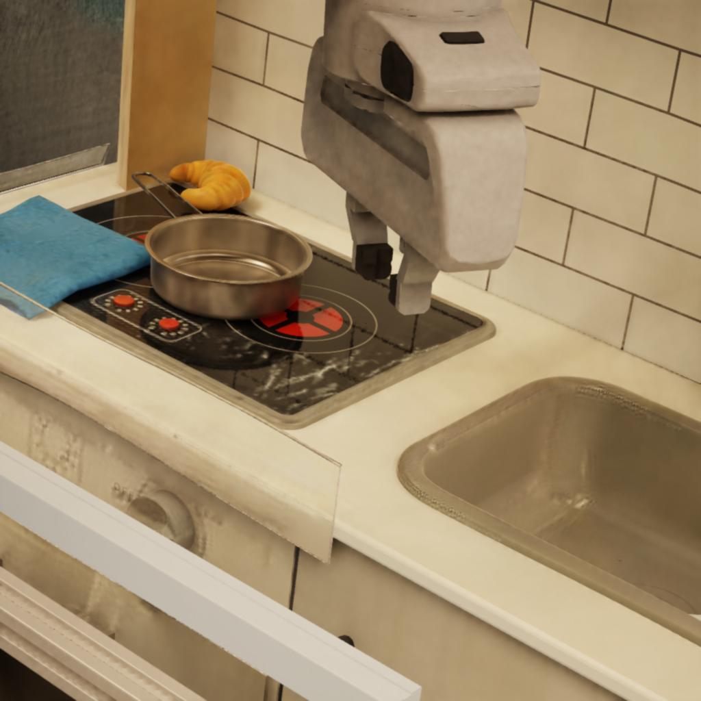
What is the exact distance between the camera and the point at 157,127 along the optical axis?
1.218 meters

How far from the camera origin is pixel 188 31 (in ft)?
3.960

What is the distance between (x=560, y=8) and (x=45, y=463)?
1.281ft

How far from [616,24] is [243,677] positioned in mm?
415

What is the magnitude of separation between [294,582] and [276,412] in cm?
9.2

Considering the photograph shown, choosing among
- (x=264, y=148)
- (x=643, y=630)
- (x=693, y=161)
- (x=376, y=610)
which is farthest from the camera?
(x=264, y=148)

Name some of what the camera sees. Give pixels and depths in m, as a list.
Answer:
- silver metal pot (241, 277): 1.106 m
- golden orange croissant (227, 187): 1.187 m

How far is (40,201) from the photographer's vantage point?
115.8 cm

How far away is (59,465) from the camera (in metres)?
1.025

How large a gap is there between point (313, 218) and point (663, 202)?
0.265 m

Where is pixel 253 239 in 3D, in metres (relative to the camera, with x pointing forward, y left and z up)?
(1.121, 0.059, 0.068)

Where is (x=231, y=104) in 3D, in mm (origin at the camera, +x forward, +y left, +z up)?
(1237, 80, 166)

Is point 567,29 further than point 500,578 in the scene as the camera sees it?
Yes

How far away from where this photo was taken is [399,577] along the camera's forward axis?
34.57 inches

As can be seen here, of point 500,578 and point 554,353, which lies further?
point 554,353

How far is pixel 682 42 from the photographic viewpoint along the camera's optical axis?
1004 mm

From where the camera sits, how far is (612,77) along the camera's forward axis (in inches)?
40.92

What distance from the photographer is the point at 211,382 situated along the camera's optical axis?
3.232 ft
